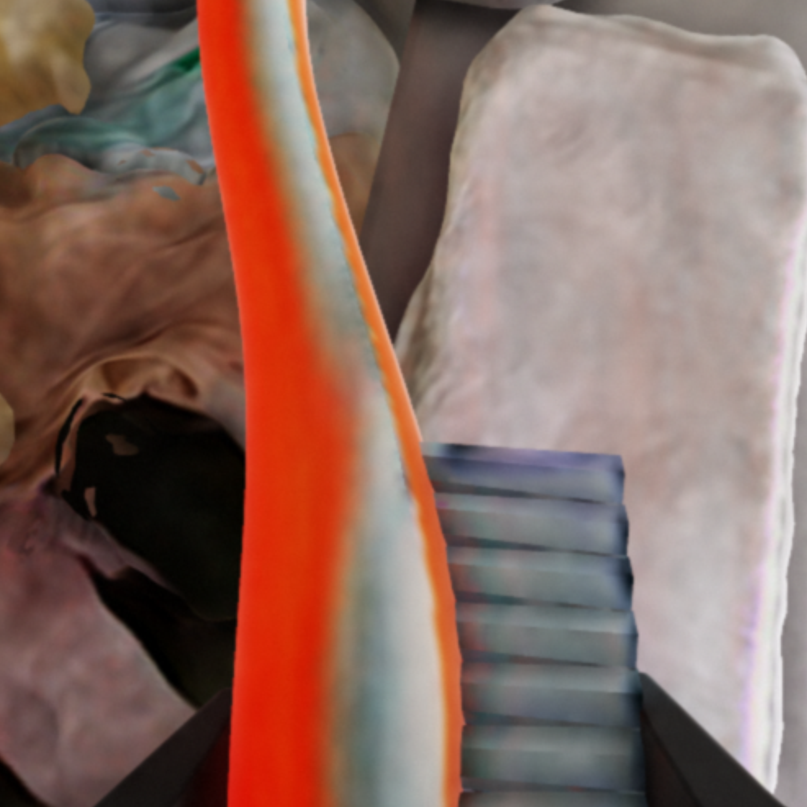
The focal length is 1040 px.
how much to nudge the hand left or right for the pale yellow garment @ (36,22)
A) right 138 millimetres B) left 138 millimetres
B) left 138 millimetres

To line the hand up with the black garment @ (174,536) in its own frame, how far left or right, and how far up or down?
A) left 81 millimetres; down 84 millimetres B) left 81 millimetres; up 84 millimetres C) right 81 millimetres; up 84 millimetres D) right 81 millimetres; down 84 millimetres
A) left 81 millimetres; down 84 millimetres

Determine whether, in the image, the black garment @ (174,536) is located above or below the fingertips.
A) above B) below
A) above

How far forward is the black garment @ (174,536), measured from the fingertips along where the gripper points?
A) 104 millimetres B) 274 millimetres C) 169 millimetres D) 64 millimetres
C) 169 millimetres

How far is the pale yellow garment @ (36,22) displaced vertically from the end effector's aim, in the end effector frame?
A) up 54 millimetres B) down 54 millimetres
A) up 54 millimetres

